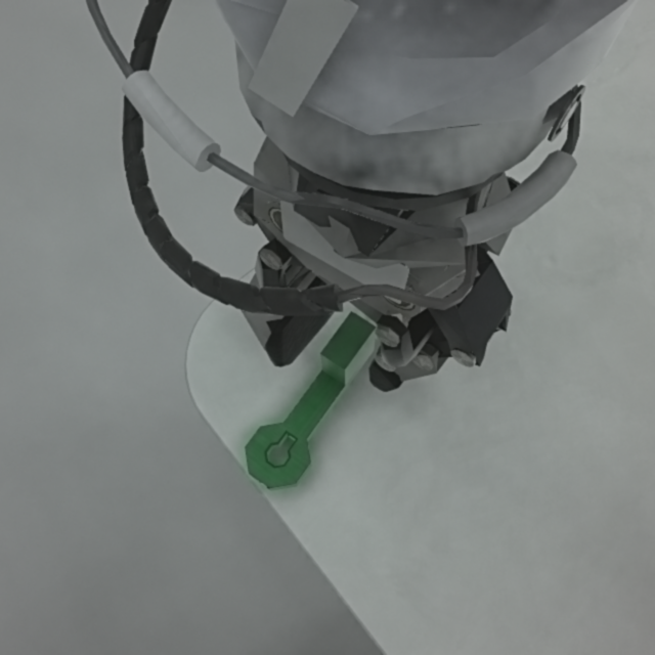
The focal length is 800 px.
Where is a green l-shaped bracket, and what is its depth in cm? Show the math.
Pixel: (345, 349)
Edge pixels: (259, 482), (374, 325)
Size in pixels = sqrt((374 - 259)**2 + (482 - 325)**2) = 195 px
Physical size ~ 7.9 cm
Distance from the camera = focal length * physical size / size in pixels = 800 * 7.9 / 195 = 32.4 cm
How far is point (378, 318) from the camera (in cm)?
25.2
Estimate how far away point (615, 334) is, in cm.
34.0
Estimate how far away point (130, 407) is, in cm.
104.1
